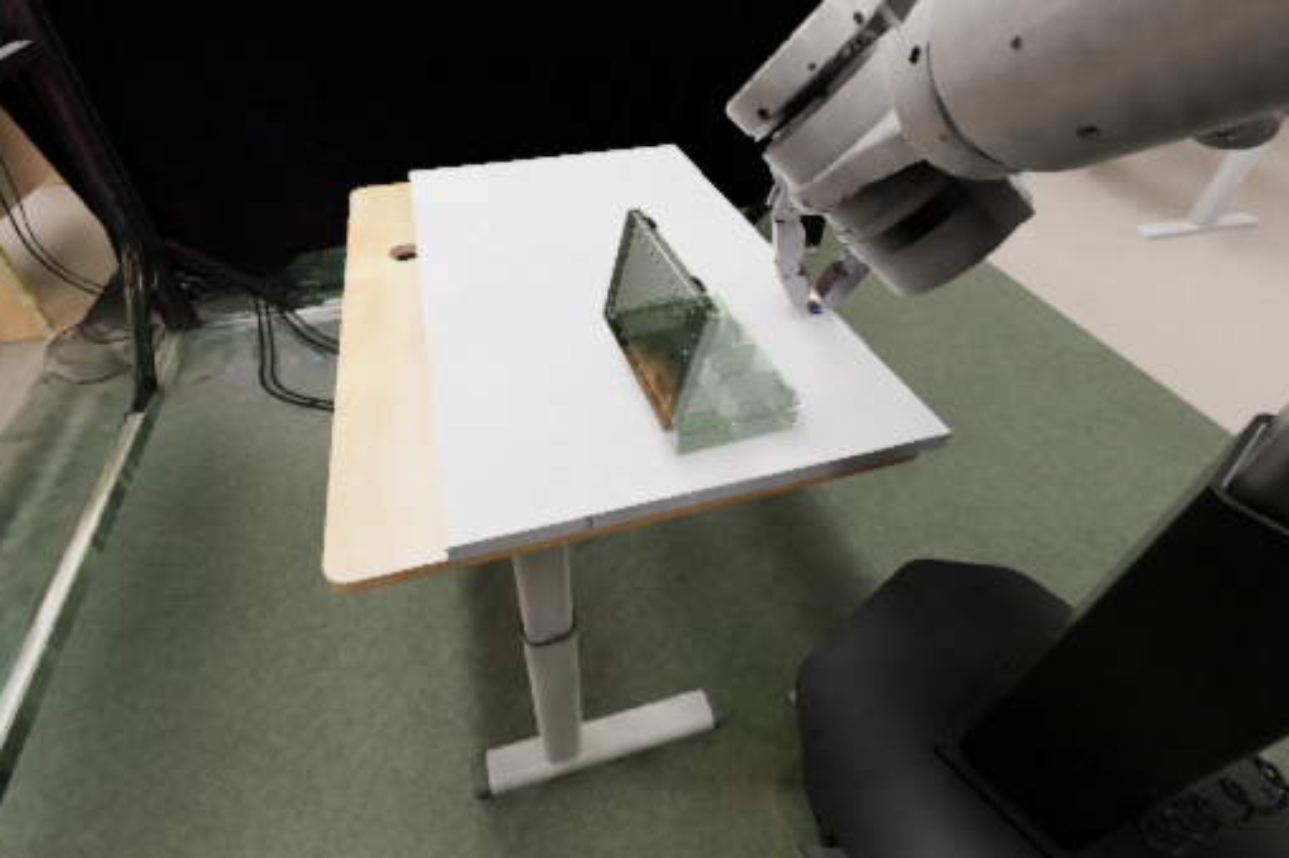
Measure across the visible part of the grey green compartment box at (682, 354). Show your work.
Physical size ≈ 22.7 cm
Endpoints: (613, 270), (751, 439)
Size in the image = sqrt((751 - 613)^2 + (439 - 270)^2) = 218 px
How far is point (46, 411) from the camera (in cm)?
161.7
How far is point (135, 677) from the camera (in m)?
1.107
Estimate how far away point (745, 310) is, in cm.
79.1
